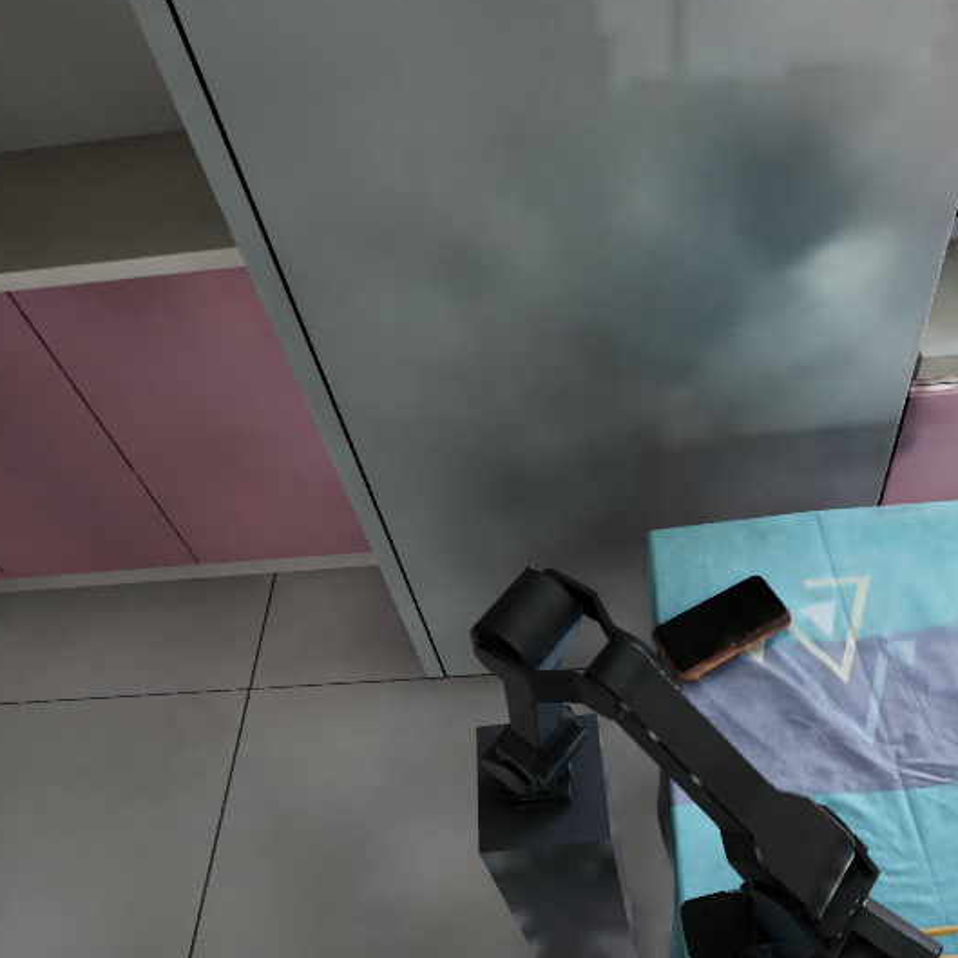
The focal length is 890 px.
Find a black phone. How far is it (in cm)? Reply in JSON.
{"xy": [701, 638], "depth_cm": 104.6}
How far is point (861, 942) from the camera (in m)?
0.625
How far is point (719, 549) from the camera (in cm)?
114.4
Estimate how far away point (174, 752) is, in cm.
185.7
